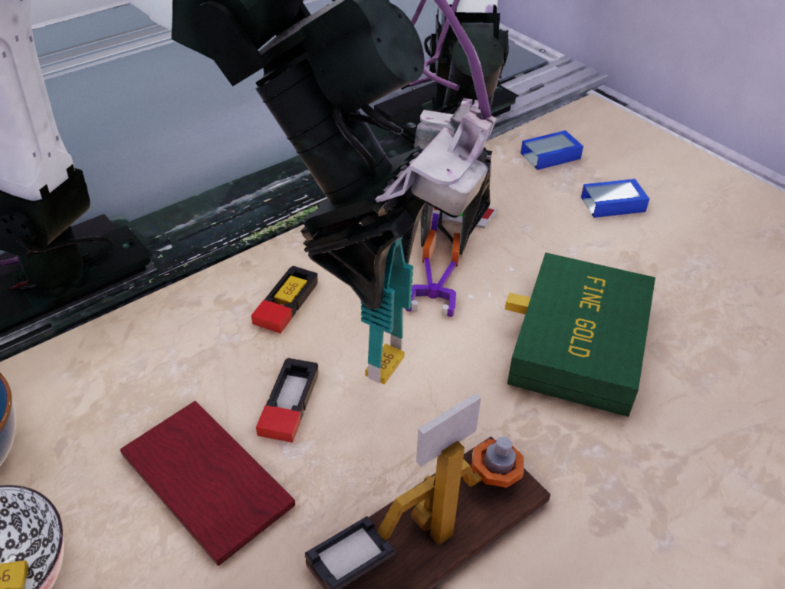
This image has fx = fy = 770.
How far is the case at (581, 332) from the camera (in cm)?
77.0
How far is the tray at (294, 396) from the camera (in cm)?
77.0
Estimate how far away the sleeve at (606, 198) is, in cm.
97.8
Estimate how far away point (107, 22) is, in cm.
139.6
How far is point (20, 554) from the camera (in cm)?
63.9
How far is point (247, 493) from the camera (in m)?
0.689
